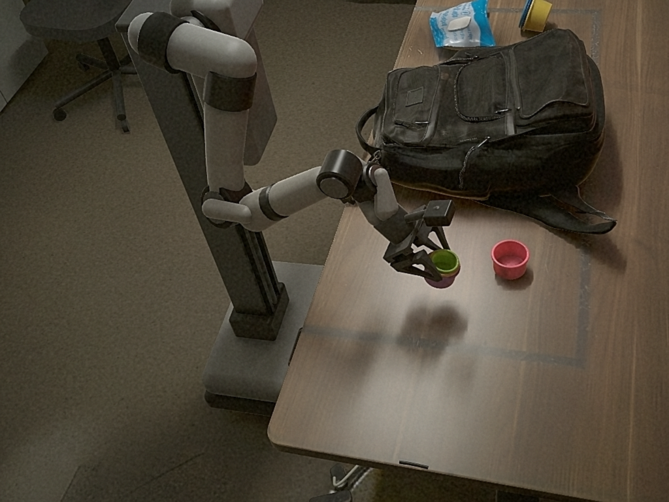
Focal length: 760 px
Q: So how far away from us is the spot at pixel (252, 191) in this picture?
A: 1.41 metres
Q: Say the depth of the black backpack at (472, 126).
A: 1.47 metres
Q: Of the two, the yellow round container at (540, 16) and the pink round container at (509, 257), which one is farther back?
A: the yellow round container
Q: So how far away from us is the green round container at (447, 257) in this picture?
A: 1.32 metres
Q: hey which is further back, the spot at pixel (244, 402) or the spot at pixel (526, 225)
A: the spot at pixel (244, 402)
